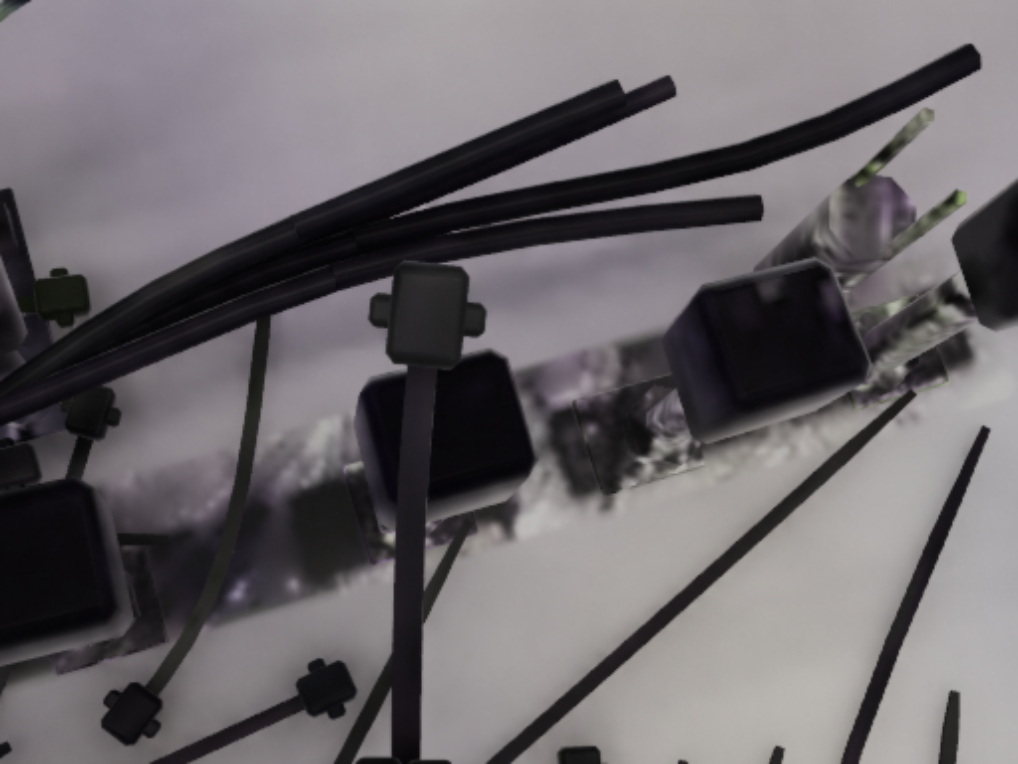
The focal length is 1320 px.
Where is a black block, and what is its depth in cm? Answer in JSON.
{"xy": [750, 377], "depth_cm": 18.4}
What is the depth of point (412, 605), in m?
0.127
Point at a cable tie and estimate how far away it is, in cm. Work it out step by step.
Location: (54, 293)
Endpoints: (34, 287), (91, 308)
Size in pixels = sqrt((91 - 34)**2 + (308 - 287)**2) = 61 px
Real size ~ 1.1 cm
Depth = focal length * real size / size in pixels = 1320 * 1.1 / 61 = 23.8 cm
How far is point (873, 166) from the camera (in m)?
0.211
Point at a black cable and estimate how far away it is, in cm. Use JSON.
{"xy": [362, 247], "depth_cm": 18.7}
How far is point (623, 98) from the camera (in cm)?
18.6
